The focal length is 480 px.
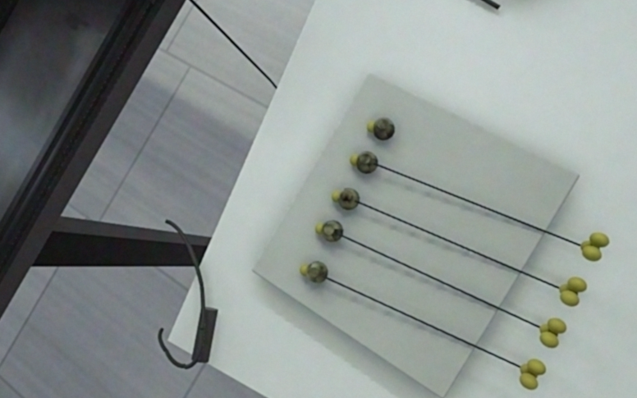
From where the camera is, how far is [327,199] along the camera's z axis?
1.275 ft

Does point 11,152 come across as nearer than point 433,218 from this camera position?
No

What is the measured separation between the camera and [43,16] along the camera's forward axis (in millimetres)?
485

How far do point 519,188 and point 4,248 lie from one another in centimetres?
45.0

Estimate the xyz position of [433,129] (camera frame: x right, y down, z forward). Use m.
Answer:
(0.090, -0.054, 0.379)

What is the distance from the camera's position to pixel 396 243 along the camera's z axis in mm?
373

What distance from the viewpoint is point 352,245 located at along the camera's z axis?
1.245 feet

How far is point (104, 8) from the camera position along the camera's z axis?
47.0cm

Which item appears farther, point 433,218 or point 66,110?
point 66,110

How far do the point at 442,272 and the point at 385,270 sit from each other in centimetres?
4.2

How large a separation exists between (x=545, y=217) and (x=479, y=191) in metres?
0.05

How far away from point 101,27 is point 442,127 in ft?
1.13

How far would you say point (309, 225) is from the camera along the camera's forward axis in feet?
1.27

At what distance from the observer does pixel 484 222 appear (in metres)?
0.36

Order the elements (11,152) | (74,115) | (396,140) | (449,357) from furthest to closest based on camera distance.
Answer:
(11,152) > (74,115) > (396,140) > (449,357)

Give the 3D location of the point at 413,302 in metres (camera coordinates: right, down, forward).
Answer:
(0.071, 0.078, 0.365)

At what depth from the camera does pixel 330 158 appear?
1.288ft
